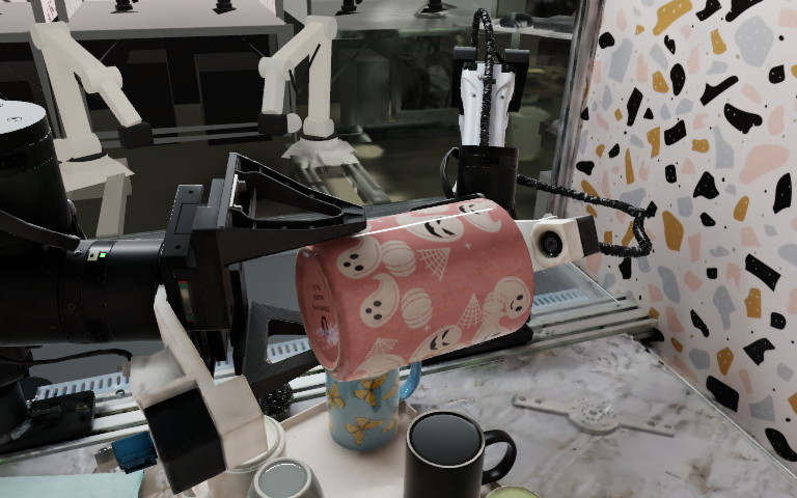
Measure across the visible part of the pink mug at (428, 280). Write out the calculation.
Real size ~ 13.9 cm
Endpoints: (302, 318), (528, 250)
Apparent size = sqrt((528 - 302)**2 + (318 - 250)**2) = 236 px
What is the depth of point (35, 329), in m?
0.314
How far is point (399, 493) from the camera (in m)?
0.669
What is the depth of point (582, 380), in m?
0.848
